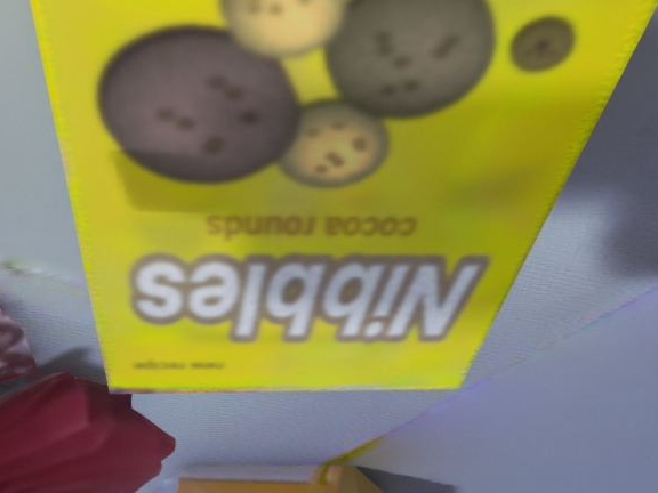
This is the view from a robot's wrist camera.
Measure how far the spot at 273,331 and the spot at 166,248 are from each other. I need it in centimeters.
3.5 cm
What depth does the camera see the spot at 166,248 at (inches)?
5.0 in
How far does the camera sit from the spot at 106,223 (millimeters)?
121 mm
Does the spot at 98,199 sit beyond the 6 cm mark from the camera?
Yep
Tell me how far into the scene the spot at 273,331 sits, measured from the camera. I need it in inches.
5.9 in
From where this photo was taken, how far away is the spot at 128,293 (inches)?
5.4 in
